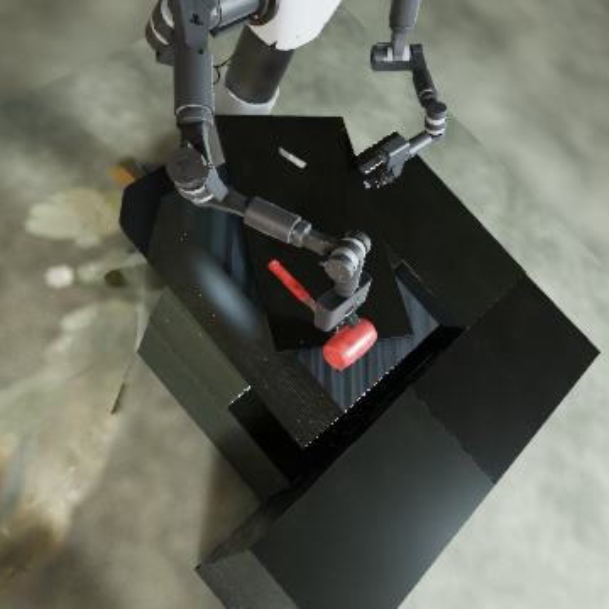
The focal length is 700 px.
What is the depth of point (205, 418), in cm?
239.5
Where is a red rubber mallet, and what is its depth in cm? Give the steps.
Position in the image: (337, 357)
Opposite edges: (328, 362), (368, 322)
Span in pixels = sqrt((368 - 328)^2 + (362 - 322)^2) = 57 px
Actual span ≈ 13.3 cm
Depth = focal length * actual span / span in pixels = 700 * 13.3 / 57 = 163.3 cm
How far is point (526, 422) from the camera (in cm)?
220.0
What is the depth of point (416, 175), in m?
2.495
